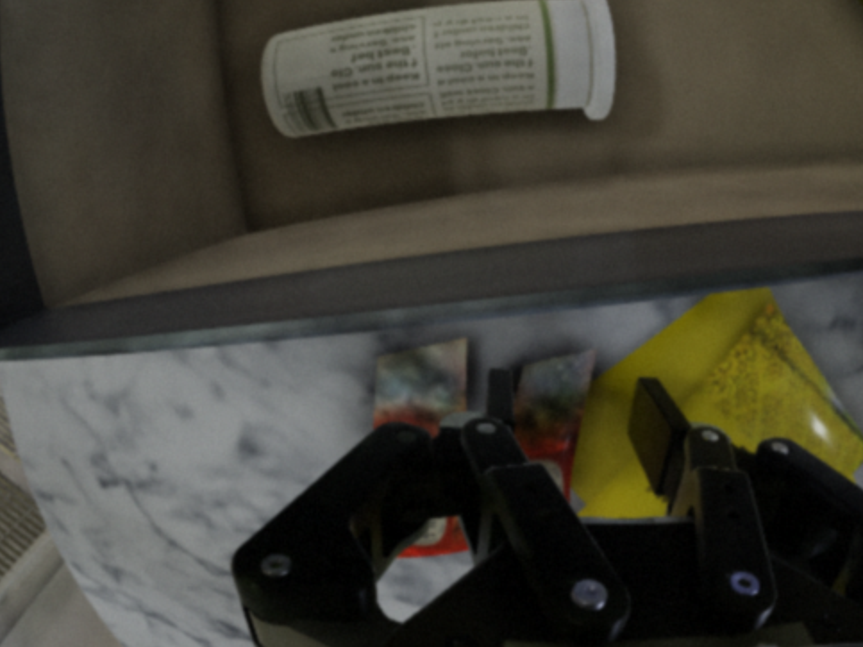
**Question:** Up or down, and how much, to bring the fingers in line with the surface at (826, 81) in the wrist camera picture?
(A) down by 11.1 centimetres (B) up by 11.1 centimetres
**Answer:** (B) up by 11.1 centimetres

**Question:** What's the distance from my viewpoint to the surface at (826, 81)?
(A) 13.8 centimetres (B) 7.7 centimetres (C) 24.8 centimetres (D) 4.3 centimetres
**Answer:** (A) 13.8 centimetres

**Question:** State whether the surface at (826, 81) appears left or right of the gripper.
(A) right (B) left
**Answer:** (A) right

